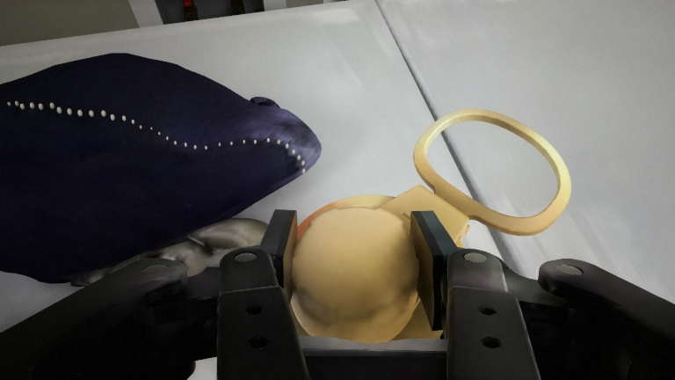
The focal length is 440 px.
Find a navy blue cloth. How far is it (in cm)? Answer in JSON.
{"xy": [128, 145], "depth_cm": 37.8}
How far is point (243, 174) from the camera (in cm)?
41.8
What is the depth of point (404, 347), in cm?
7.2
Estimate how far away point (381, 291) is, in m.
0.124
